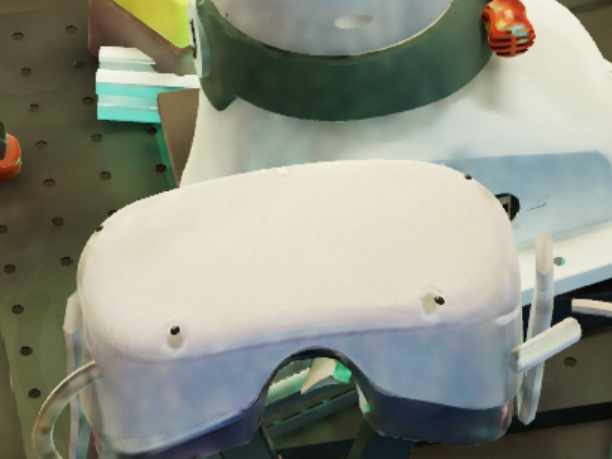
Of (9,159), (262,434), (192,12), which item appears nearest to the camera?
(262,434)

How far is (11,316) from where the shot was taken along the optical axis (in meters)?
1.594

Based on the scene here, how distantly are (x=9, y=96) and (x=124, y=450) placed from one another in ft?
1.160

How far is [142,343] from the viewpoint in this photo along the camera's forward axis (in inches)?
51.83

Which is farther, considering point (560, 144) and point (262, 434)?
point (560, 144)

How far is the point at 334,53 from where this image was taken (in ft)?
4.800

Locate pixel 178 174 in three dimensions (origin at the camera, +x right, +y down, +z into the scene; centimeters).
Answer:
(-5.8, -2.5, 161.4)

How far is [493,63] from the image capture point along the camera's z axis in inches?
59.69

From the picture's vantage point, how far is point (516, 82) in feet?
4.990

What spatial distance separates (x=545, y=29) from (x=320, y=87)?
0.133m

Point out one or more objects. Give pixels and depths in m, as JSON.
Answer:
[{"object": "vr headset", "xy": [226, 271], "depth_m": 1.326}, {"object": "white cable", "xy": [608, 310], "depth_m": 1.364}]

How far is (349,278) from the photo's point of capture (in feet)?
4.327

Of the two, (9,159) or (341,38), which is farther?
(9,159)

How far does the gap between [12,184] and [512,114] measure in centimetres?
26.5

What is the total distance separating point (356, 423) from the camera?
154.9 centimetres

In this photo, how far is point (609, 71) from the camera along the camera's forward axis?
164.5cm

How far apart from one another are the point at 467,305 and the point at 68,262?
1.133 feet

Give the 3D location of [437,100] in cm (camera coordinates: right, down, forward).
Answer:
(5.6, -5.4, 149.3)
